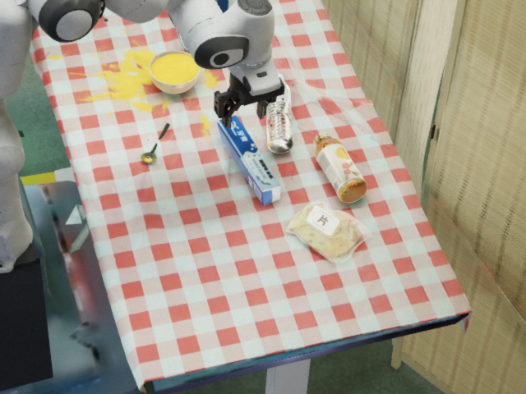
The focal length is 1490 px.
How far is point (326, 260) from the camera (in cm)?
307.8
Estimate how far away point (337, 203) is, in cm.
318.1
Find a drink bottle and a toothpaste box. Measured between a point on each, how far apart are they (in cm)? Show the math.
Drink bottle: pixel (334, 169), depth ≈ 316.9 cm
Toothpaste box: pixel (269, 187), depth ≈ 314.2 cm
Gap across the image ≈ 14.3 cm
Depth gap = 316.9 − 314.2 = 2.7 cm
Total distance = √(gap across the image² + depth gap²) = √(14.3² + 2.7²) = 14.6 cm
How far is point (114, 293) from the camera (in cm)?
300.1
